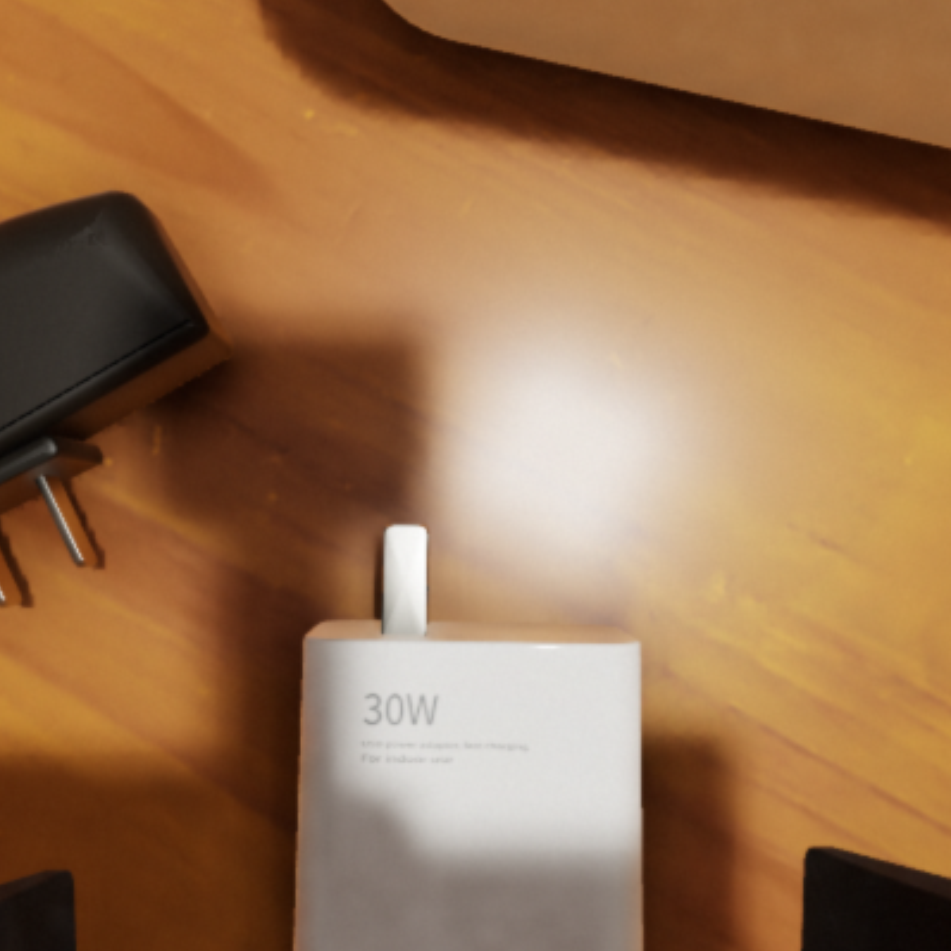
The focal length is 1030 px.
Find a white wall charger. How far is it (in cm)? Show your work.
Pixel: (485, 737)
Edges: (297, 804), (641, 811)
Size in the image = √((641 − 297)² + (811 − 804)²) = 344 px
Physical size ≈ 4.5 cm
Distance = focal length × physical size ÷ size in the image = 1030 × 4.5 ÷ 344 = 13.5 cm
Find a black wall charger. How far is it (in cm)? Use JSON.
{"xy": [77, 303], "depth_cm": 14.8}
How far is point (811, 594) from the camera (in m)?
0.164
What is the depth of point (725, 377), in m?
0.168
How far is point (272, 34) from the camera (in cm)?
17.6
